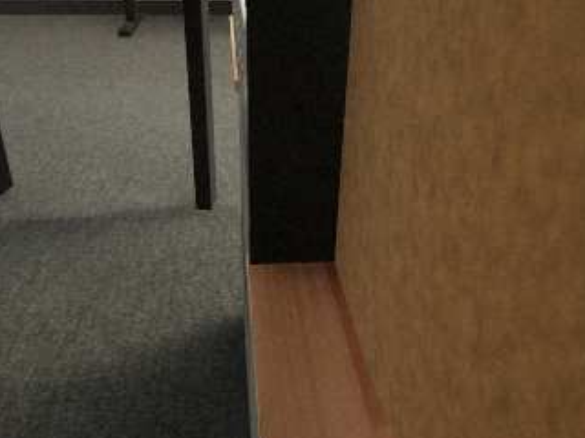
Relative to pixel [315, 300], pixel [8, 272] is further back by 952 millimetres.
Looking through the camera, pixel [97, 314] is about 1083 millimetres away.
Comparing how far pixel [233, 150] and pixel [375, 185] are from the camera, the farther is pixel [233, 150].
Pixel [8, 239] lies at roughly 1317 millimetres from the camera.
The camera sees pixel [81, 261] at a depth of 1243 millimetres.
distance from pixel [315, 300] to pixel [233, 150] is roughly 1616 millimetres
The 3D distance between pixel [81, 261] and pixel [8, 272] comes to 143 millimetres.
